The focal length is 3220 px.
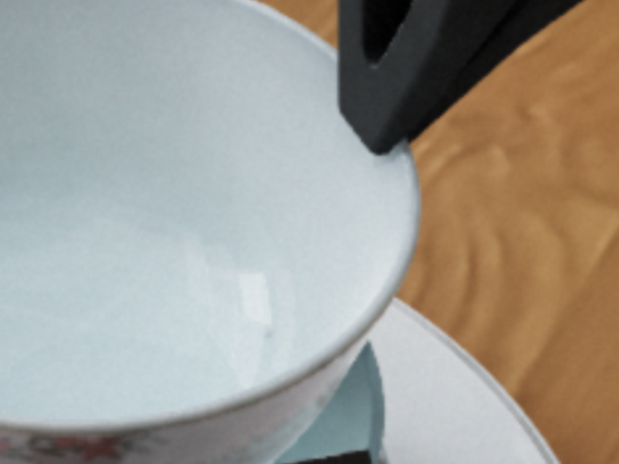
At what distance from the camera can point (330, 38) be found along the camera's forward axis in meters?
0.783

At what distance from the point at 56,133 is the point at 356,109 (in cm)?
6.6

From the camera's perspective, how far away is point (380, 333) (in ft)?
2.196

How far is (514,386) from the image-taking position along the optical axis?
0.695 m

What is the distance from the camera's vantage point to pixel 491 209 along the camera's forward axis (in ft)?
2.425

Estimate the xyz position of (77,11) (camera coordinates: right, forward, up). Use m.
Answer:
(-0.041, 0.570, 0.039)

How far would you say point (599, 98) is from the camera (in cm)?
77.2

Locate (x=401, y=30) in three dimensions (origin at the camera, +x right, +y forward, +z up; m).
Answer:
(0.015, 0.523, 0.033)

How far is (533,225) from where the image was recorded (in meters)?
0.736

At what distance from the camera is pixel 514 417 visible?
2.132ft

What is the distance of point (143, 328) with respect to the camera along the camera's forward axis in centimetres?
56.7

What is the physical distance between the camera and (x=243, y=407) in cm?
49.1

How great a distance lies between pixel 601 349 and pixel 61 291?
17.3 cm

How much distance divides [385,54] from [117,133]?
0.229 feet

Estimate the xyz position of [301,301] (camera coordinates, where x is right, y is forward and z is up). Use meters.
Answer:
(-0.001, 0.560, -0.012)
